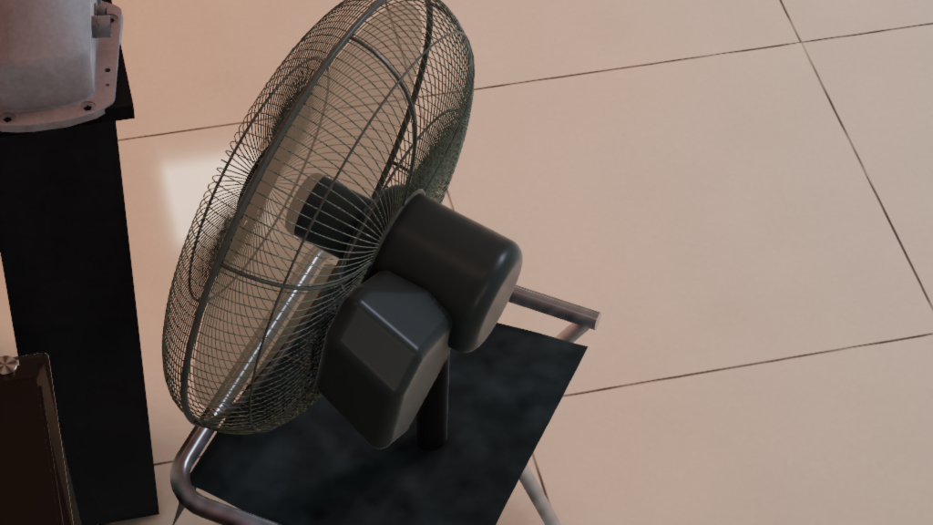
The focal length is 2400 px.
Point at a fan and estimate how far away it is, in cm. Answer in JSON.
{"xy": [445, 294], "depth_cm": 232.8}
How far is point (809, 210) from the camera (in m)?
3.425
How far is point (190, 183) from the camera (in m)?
3.429
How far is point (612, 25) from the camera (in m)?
3.685
